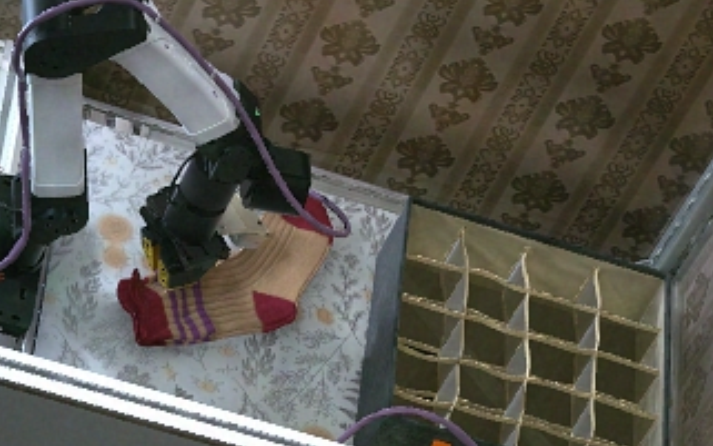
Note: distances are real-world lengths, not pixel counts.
How much is the distance from the spot at column 407, row 9 to the spot at column 194, row 256?
They're about 40 centimeters apart.
Find the real distance, not the image one, between the spot at column 78, row 49 and the spot at column 225, row 378.
Approximately 49 centimeters.
Along the viewing direction, how far away is the spot at column 227, row 27?
Approximately 455 centimeters.
How far does the camera sit from the spot at column 694, row 331?
I'd say 466 centimeters.
Please give distance of the spot at column 227, row 27 from the spot at column 694, row 331.
That's roughly 64 centimeters.
the depth at the spot at column 225, row 378?
Its depth is about 439 centimeters.
How far off is the spot at column 618, row 92 from whoever took this picture?
Approximately 458 centimeters.
What's the depth of the spot at column 78, row 49 in this frame?
406 centimeters.
